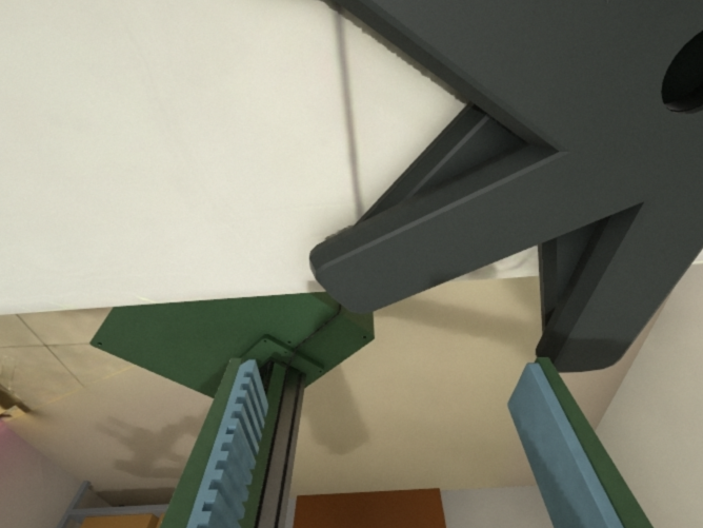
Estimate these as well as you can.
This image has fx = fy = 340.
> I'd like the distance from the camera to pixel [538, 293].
1062 millimeters
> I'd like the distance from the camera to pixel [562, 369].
158 millimeters
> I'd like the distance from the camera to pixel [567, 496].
78 millimeters
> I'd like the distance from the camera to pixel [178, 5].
102 millimeters
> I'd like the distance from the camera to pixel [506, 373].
1299 millimeters
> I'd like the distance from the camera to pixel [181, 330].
824 millimeters
